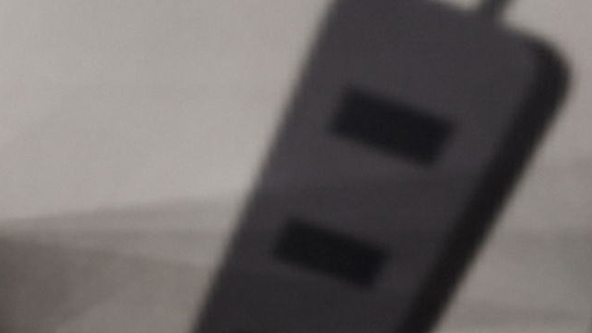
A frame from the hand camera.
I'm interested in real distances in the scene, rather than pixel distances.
Operator: Please estimate how far pixel (x=9, y=161) lies from pixel (x=372, y=32).
Robot: approx 2.4 centimetres
Operator: Depth estimate for pixel (x=30, y=190), please.
Robot: Pixel (x=30, y=190) sits about 5.7 centimetres away.
Operator: Pixel (x=347, y=87) — depth?
Robot: About 5.3 centimetres from the camera.
Operator: distance from camera to pixel (x=25, y=109)?
Robot: Maybe 5.5 centimetres.
Operator: Check whether the distance from the camera to pixel (x=34, y=191) exceeds 3 centimetres. Write 1 for yes and 0 for no.
Robot: 1
Operator: Please compute the straight-line distance between pixel (x=25, y=109) and pixel (x=34, y=191).
Robot: Straight line: 0.6 centimetres.
Operator: Compute the depth of pixel (x=578, y=282) in camera coordinates.
Robot: Depth: 5.9 centimetres.
Operator: What's the camera depth reading for pixel (x=372, y=32)?
Robot: The camera is 5.1 centimetres from pixel (x=372, y=32).
